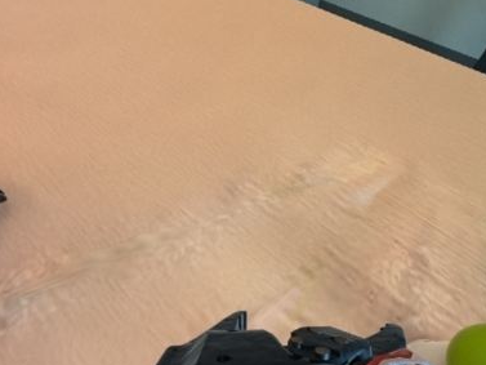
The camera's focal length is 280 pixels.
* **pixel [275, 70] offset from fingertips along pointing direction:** 0.325 meters
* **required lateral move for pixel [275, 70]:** right
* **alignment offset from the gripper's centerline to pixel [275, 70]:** 0.016 meters right / 0.301 meters up
